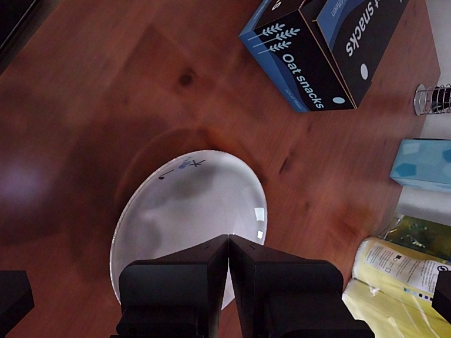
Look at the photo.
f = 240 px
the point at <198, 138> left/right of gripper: left
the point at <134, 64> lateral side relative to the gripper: left
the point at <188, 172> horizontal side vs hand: left
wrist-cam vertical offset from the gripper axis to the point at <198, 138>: up 5.2 centimetres
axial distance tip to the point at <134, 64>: 9.4 centimetres
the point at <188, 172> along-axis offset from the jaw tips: 10.4 centimetres
